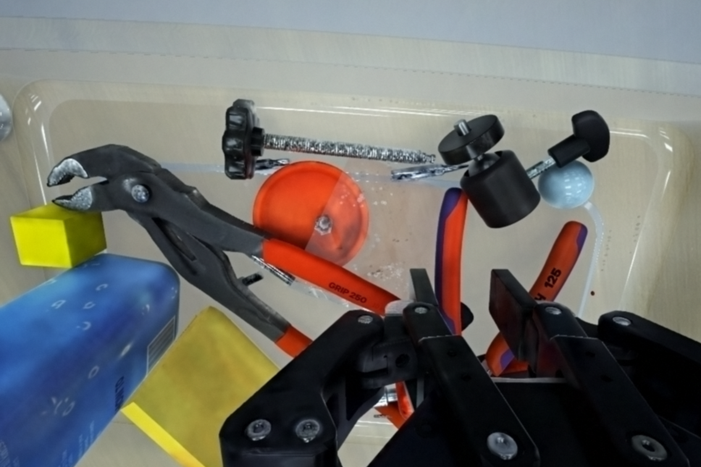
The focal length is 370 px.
The pliers at 140,177 are located 159 mm from the end effector's fingertips.
The picture puts the small yellow cube at a depth of 182 mm.
I can touch the point at 298,350 with my fingertips by moving 80 mm to the left, 49 mm down and 24 mm forward.
